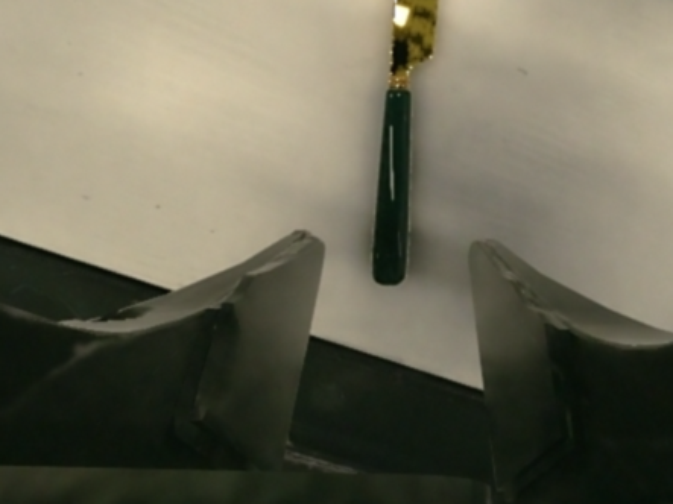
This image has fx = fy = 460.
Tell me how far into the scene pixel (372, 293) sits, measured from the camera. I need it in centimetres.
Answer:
Looks like 21.5 centimetres.
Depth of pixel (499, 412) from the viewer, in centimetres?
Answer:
The camera is 11.0 centimetres from pixel (499, 412).
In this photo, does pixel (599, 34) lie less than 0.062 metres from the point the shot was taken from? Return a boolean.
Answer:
False
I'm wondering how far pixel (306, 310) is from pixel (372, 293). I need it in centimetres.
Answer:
8.3 centimetres
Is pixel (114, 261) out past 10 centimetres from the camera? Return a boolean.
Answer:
True
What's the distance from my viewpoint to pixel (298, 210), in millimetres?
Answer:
It's about 203 millimetres away.
